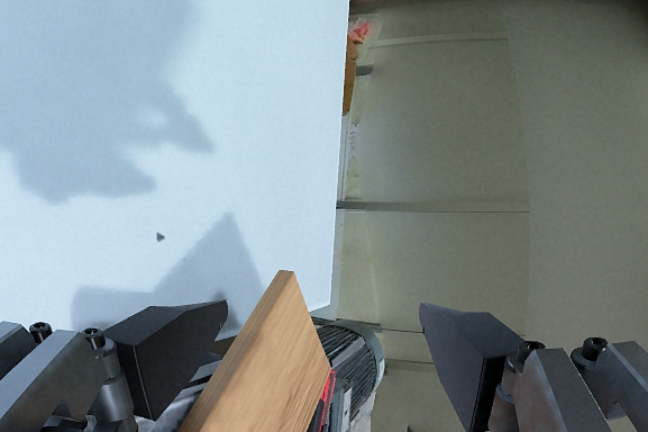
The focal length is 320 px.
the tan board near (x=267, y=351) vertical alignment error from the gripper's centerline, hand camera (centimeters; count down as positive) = 5.1
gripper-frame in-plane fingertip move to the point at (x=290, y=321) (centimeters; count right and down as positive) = (-2.6, 4.1)
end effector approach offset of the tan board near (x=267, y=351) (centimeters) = 5.7
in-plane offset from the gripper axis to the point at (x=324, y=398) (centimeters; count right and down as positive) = (-1.0, 16.0)
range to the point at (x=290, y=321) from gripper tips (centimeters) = 9.7
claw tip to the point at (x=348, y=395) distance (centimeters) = 36.5
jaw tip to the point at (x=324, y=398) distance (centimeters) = 22.8
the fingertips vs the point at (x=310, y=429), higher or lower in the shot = higher
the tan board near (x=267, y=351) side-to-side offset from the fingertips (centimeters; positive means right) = -3.6
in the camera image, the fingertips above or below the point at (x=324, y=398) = above
